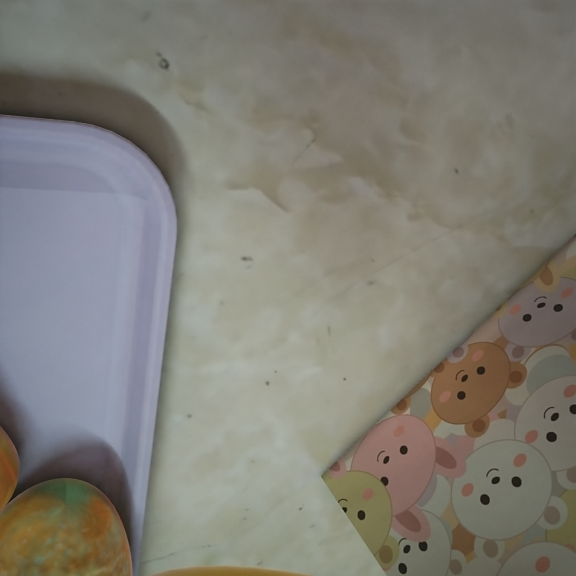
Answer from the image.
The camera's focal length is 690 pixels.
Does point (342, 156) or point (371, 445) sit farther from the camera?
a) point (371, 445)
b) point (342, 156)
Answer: a
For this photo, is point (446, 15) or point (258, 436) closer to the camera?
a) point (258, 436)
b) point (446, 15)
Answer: b
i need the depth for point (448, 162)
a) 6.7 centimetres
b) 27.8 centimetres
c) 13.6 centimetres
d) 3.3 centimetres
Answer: b
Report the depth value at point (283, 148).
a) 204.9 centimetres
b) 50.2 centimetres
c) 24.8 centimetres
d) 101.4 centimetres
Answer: c
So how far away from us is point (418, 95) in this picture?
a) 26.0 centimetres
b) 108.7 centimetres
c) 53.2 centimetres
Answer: a
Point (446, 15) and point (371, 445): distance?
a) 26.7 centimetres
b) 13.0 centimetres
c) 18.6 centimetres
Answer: c
